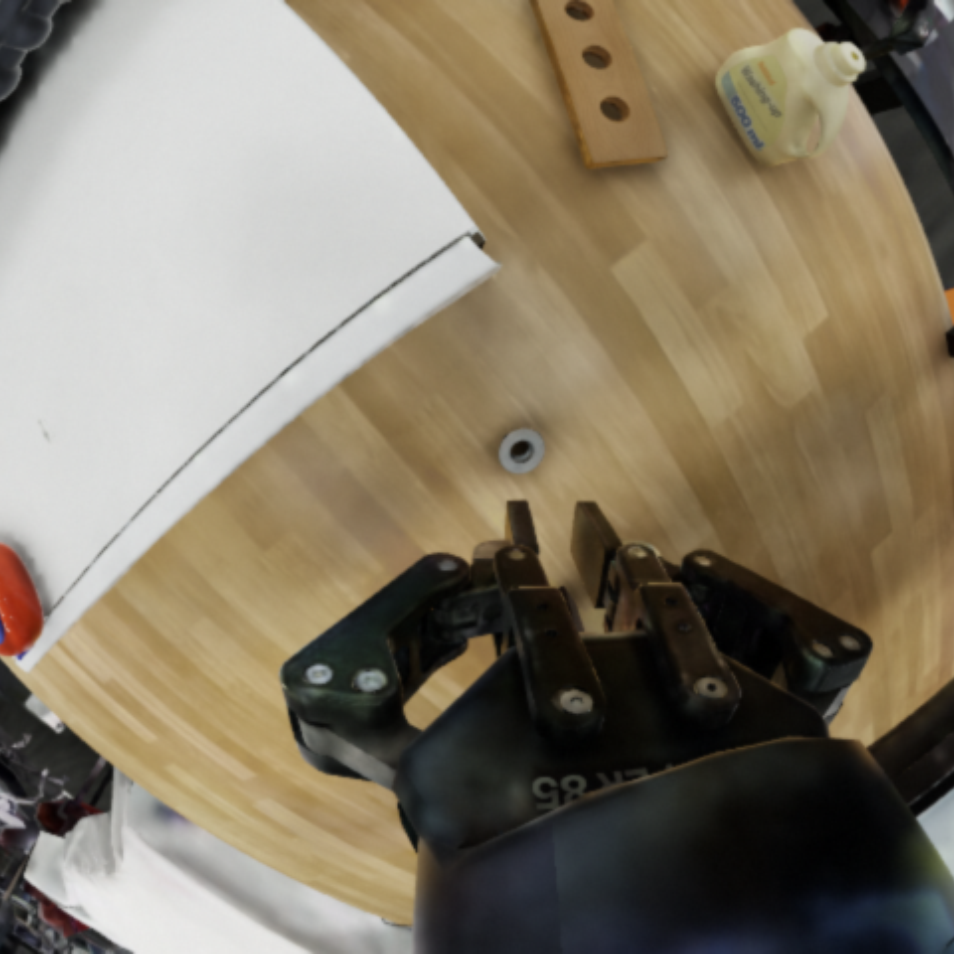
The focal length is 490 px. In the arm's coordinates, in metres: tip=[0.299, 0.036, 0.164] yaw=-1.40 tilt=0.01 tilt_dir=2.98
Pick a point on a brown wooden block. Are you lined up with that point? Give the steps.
Brown wooden block: pixel (636, 110)
Spot straight below the gripper: (524, 454)
Offset right in the picture ~ 0.052 m
Offset up in the picture ~ 0.179 m
Picture right, in the arm's axes = (cos(yaw), sin(yaw)) = (cos(-1.40), sin(-1.40)) = (0.170, -0.985)
Picture up, in the arm's axes = (-sin(yaw), cos(yaw)) = (0.985, 0.170)
Move = offset right * picture right + offset up * picture up = 0.052 * (0.170, -0.985) + 0.179 * (0.985, 0.170) = (0.185, -0.021) m
Goal = tip + move = (0.299, 0.036) + (0.185, -0.021) = (0.484, 0.015) m
Distance to move = sqrt(0.185**2 + (-0.021)**2) = 0.186 m
Lined up (within 0.02 m)? 0.186 >= 0.02, so no
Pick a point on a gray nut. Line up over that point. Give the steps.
Gray nut: pixel (509, 464)
Spot straight below the gripper: (524, 454)
Offset right in the picture ~ -0.009 m
Offset up in the picture ~ -0.003 m
Picture right, in the arm's axes = (cos(yaw), sin(yaw)) = (cos(-1.40), sin(-1.40)) = (0.170, -0.985)
Picture up, in the arm's axes = (-sin(yaw), cos(yaw)) = (0.985, 0.170)
Move = offset right * picture right + offset up * picture up = -0.009 * (0.170, -0.985) + (-0.003) * (0.985, 0.170) = (-0.004, 0.008) m
Goal = tip + move = (0.299, 0.036) + (-0.004, 0.008) = (0.295, 0.044) m
Distance to move = sqrt((-0.004)**2 + 0.008**2) = 0.009 m
Lined up to begin with (within 0.02 m)? 0.009 < 0.02, so yes
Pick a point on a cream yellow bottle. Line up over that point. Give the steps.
Cream yellow bottle: pixel (772, 108)
Spot straight below the gripper: (524, 454)
Offset right in the picture ~ 0.112 m
Offset up in the picture ~ 0.185 m
Picture right, in the arm's axes = (cos(yaw), sin(yaw)) = (cos(-1.40), sin(-1.40)) = (0.170, -0.985)
Picture up, in the arm's axes = (-sin(yaw), cos(yaw)) = (0.985, 0.170)
Move = offset right * picture right + offset up * picture up = 0.112 * (0.170, -0.985) + 0.185 * (0.985, 0.170) = (0.201, -0.079) m
Goal = tip + move = (0.299, 0.036) + (0.201, -0.079) = (0.500, -0.043) m
Distance to move = sqrt(0.201**2 + (-0.079)**2) = 0.216 m
Lined up to begin with (within 0.02 m)? 0.216 >= 0.02, so no
